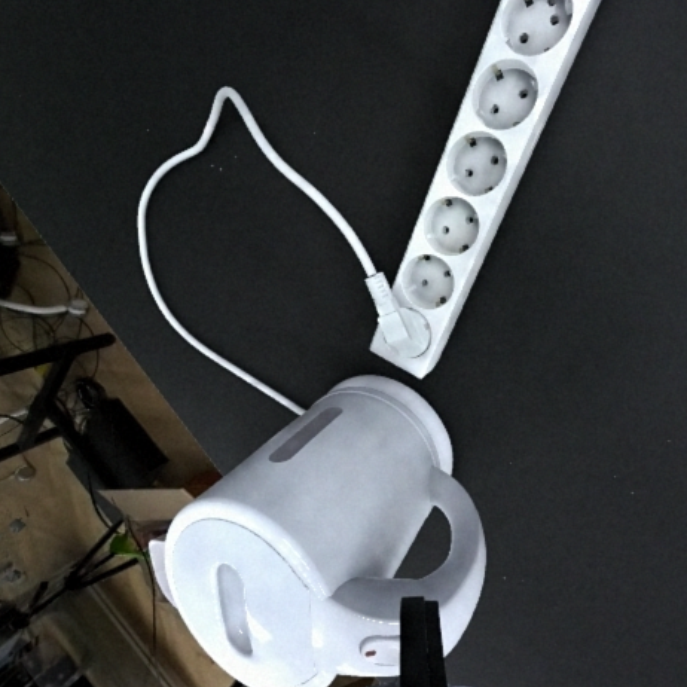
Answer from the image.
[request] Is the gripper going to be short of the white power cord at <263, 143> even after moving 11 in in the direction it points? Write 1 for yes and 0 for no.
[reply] 0
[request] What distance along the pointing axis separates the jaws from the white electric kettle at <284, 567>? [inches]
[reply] About 2.9 in.
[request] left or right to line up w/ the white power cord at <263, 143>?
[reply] Left.
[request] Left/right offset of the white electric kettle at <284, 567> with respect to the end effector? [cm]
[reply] Left by 6.4 cm.
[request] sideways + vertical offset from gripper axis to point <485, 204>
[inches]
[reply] Right by 1.8 in; up by 6.2 in.
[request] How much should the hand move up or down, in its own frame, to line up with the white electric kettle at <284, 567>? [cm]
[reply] Down by 3.3 cm.
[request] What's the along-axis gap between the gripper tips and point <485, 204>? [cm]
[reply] About 14.7 cm.
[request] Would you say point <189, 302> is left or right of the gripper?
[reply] Left.
